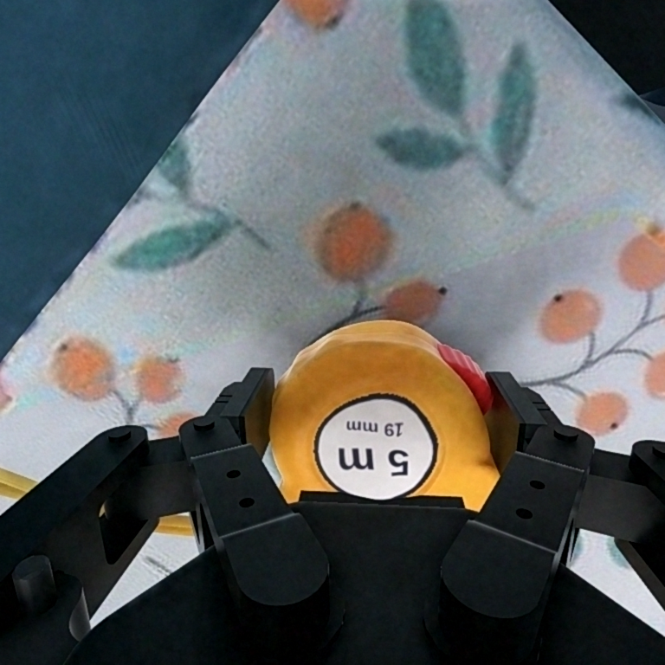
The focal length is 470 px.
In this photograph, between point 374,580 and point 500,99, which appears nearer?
point 374,580

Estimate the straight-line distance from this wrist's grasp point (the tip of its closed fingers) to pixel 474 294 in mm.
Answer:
55

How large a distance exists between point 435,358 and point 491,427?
0.03 metres

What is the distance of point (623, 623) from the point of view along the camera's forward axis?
0.06m

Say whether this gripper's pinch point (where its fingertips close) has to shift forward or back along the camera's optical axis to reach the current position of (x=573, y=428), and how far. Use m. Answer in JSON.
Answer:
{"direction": "back", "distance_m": 0.049}

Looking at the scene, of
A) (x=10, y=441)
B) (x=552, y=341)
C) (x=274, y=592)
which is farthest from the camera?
(x=10, y=441)

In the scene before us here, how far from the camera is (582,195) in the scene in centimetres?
16.2

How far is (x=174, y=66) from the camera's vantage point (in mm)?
161

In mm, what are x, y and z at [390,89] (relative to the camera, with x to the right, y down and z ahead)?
(19, -81, 157)

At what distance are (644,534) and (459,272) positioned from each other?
0.10 m

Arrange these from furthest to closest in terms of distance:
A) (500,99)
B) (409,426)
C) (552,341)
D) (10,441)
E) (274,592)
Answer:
(10,441) → (552,341) → (500,99) → (409,426) → (274,592)

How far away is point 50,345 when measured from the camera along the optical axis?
0.20 m

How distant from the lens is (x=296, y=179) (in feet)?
0.55

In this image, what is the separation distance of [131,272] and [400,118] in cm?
11.5

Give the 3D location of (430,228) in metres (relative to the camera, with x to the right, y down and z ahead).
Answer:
(0.035, -0.037, 0.169)

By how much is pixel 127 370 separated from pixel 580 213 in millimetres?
183

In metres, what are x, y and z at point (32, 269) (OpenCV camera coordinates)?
(-0.119, -0.025, 0.187)

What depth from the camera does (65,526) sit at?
0.08 metres

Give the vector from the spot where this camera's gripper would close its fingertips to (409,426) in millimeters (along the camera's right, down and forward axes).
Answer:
(7, 5, -24)

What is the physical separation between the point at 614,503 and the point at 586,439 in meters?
0.01

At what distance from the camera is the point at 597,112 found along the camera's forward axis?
6.07 inches

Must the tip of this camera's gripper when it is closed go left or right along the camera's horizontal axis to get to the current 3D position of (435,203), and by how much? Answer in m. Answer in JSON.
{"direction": "right", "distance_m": 0.022}

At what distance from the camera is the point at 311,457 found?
138mm

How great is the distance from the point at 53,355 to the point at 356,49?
6.54 inches

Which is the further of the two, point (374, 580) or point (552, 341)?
point (552, 341)

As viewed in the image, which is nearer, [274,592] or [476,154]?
[274,592]

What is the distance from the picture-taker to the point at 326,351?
13.3 cm
